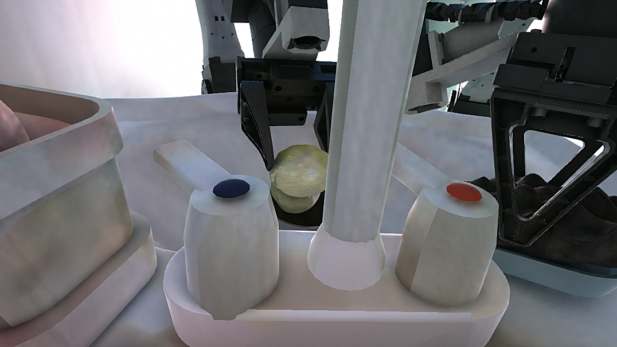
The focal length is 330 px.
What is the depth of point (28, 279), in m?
0.118
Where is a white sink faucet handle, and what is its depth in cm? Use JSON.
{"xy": [217, 244], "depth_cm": 12.3}
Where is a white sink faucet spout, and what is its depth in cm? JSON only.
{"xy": [377, 39], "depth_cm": 10.2}
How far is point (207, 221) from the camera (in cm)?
12.2
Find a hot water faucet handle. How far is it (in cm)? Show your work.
Position in the image: (425, 258)
Opposite edges: (437, 305), (446, 175)
Size in pixels = sqrt((446 - 437)^2 + (305 - 175)^2) = 130 px
Actual size: about 5.9 cm
Distance from the camera = focal length * actual size / size in pixels = 330 * 5.9 / 130 = 15.0 cm
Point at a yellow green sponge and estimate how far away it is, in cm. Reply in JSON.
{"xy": [295, 176], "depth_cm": 27.7}
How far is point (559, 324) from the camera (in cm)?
18.0
